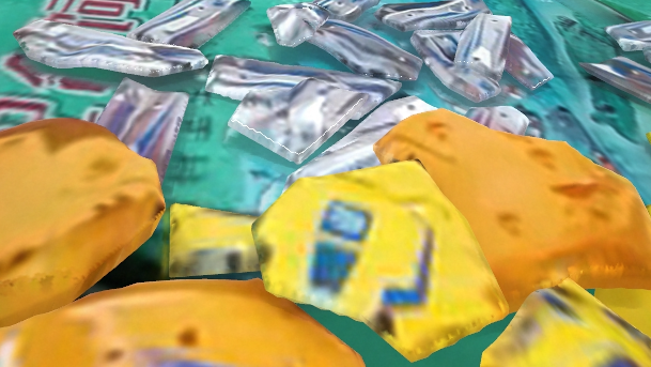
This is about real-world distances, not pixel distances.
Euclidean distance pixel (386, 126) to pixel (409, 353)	0.095 meters
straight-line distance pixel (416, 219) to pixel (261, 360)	0.049 meters
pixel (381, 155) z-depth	0.157 meters
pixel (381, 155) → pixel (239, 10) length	0.110 meters
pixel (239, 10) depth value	0.233 meters
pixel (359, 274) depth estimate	0.112 meters
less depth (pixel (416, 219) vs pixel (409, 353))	pixel (409, 353)
